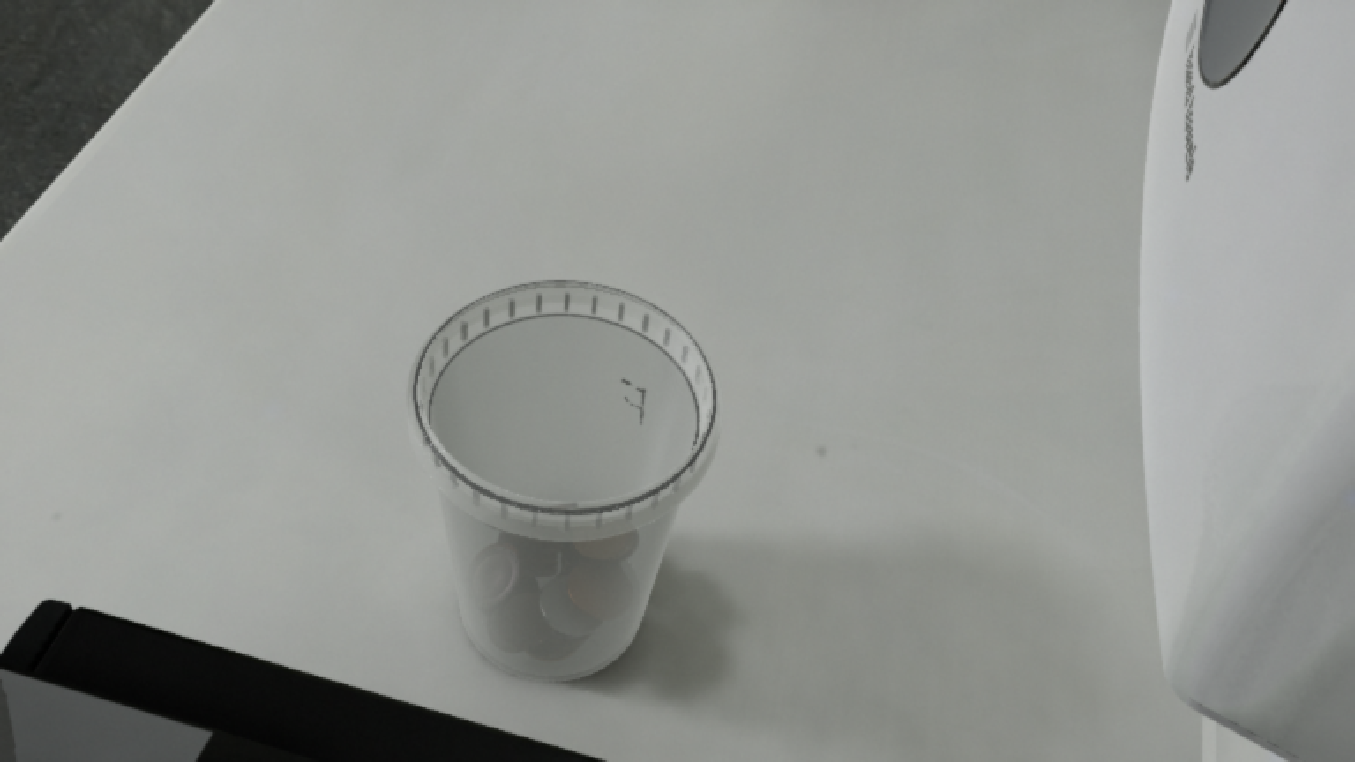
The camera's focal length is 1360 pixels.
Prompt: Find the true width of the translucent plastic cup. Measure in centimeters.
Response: 9.8

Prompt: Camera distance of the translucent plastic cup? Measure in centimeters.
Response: 54.5

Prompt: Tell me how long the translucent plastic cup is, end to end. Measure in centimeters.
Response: 14.3

